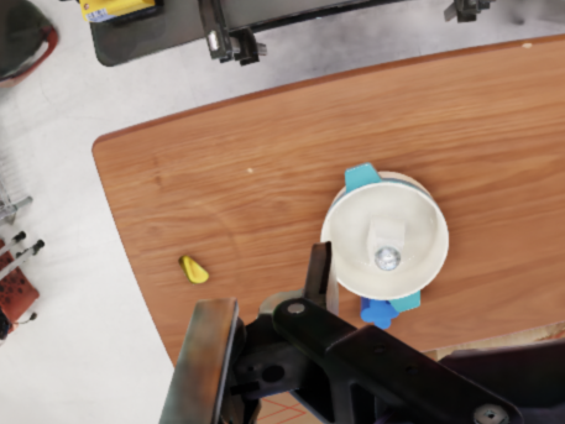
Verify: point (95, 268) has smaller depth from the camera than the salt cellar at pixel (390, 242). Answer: No
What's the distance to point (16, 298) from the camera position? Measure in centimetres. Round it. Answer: 149 centimetres
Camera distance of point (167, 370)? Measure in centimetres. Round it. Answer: 163 centimetres
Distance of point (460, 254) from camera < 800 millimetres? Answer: Yes
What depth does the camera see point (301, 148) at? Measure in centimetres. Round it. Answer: 50 centimetres
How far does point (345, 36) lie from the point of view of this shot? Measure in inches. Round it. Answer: 45 inches
